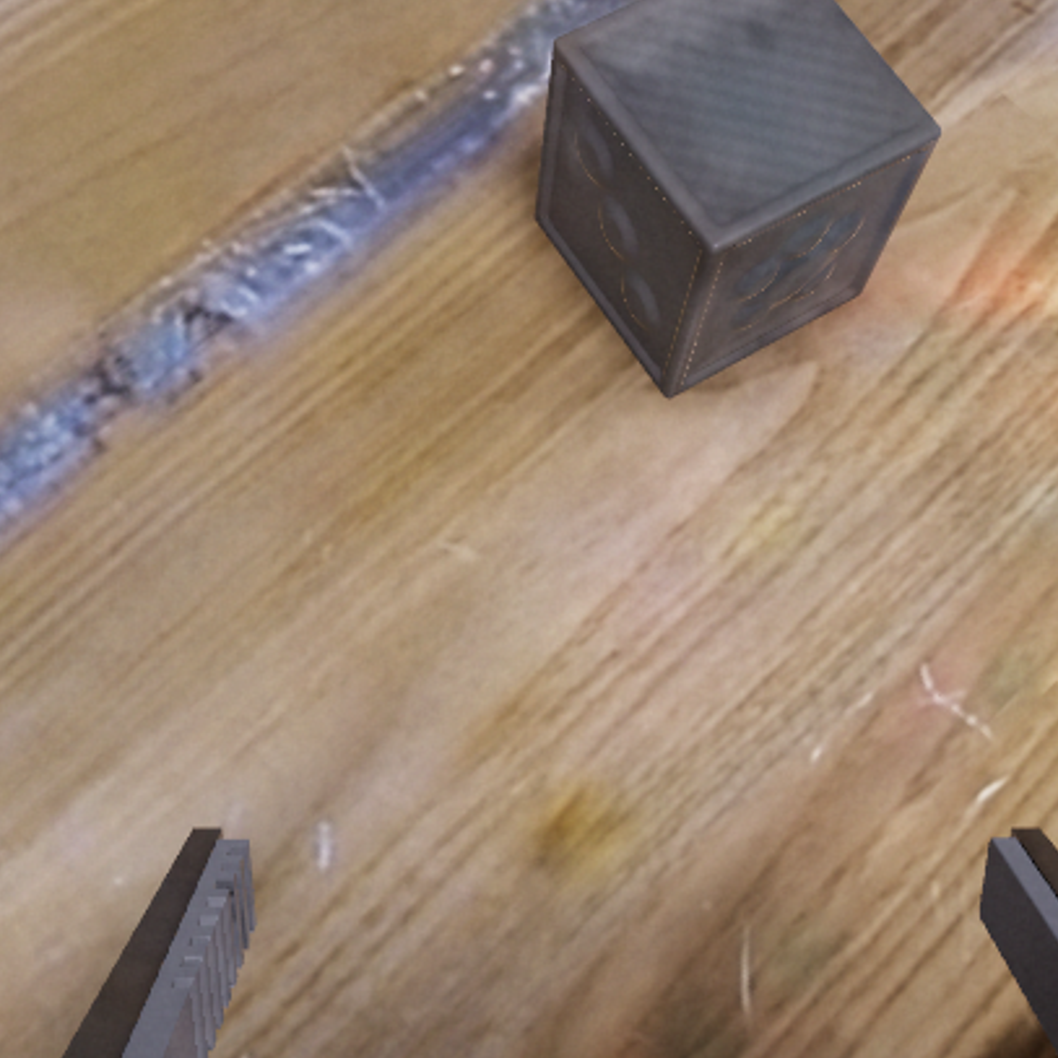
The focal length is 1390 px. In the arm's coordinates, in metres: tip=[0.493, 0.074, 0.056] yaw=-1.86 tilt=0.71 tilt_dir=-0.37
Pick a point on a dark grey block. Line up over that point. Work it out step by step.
Dark grey block: at (729, 193)
Where the gripper would land: (551, 971)
Error right in the image ~ 0.030 m
Error up in the image ~ 0.136 m
Image right, in the arm's axes = (cos(yaw), sin(yaw)) = (cos(-1.86), sin(-1.86)) = (-0.285, -0.958)
Image up, in the arm's axes = (-sin(yaw), cos(yaw)) = (0.958, -0.285)
Move = error right * image right + error up * image up = 0.030 * (-0.285, -0.958) + 0.136 * (0.958, -0.285) = (0.122, -0.068) m
Target = tip + move = (0.493, 0.074) + (0.122, -0.068) = (0.615, 0.006) m
Distance to move = sqrt(0.122**2 + (-0.068)**2) = 0.140 m
Already lined up (within 0.02 m)? 0.140 >= 0.02, so no
